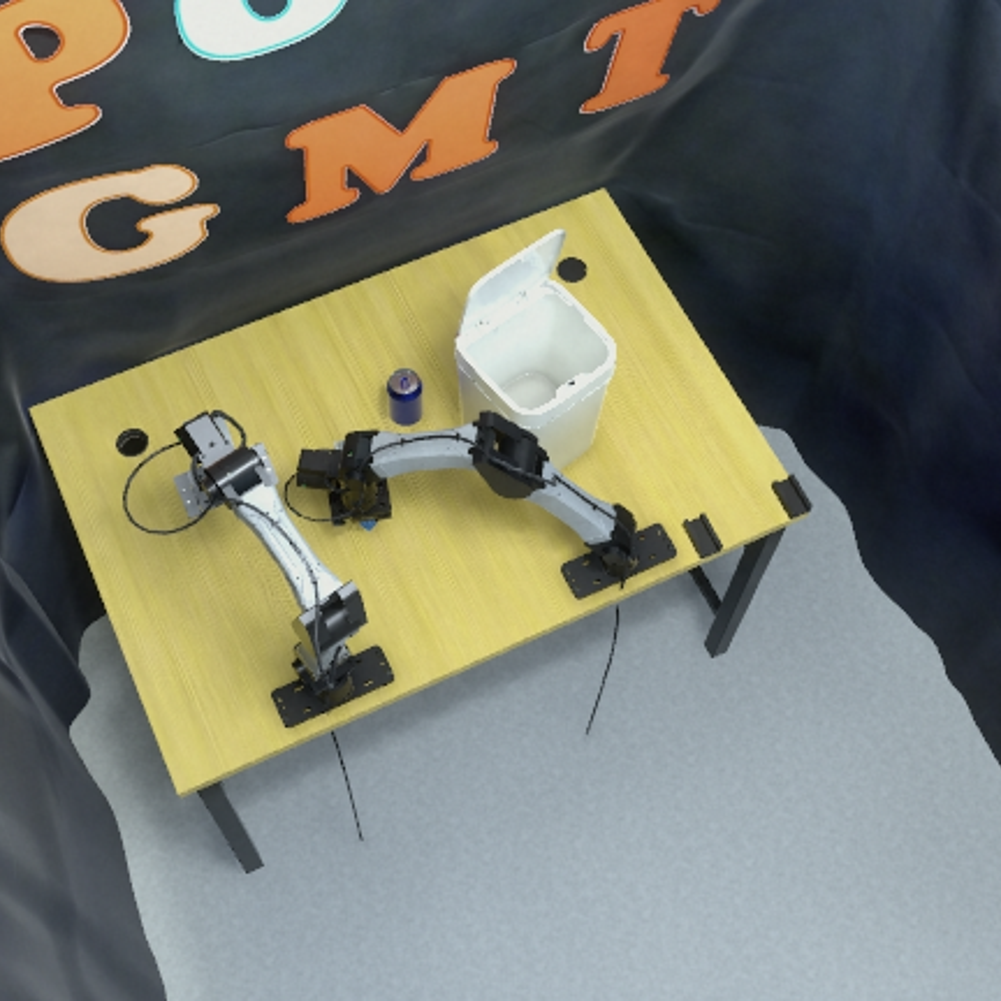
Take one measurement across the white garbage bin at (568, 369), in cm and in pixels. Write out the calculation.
Physical span ~ 26.6 cm
Edges: (460, 319), (616, 366)
Span in the image = sqrt((616 - 460)**2 + (366 - 319)**2) = 163 px
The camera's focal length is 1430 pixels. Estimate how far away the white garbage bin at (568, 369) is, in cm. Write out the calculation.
Distance = focal length * physical span / span in the image = 1430 * 26.6 / 163 = 233.4 cm
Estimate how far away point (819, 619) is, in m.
3.250
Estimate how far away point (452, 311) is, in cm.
273.5
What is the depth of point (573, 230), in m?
2.822
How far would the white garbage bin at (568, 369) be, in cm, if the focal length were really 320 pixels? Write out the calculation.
Distance = focal length * physical span / span in the image = 320 * 26.6 / 163 = 52.2 cm
